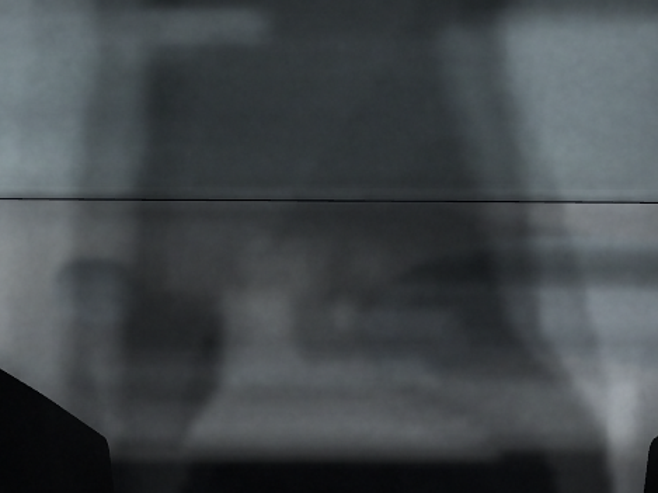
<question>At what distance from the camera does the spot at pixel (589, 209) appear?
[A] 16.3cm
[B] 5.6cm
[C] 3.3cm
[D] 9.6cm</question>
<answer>D</answer>
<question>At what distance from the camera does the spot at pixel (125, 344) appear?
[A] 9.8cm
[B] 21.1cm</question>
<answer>A</answer>
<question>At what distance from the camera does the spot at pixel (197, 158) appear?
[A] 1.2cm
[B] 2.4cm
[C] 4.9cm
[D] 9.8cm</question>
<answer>D</answer>
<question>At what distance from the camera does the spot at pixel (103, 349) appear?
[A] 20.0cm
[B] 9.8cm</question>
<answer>B</answer>
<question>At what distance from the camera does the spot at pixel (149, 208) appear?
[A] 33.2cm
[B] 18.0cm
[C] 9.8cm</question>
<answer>C</answer>
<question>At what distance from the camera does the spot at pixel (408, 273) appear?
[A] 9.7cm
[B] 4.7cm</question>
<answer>A</answer>
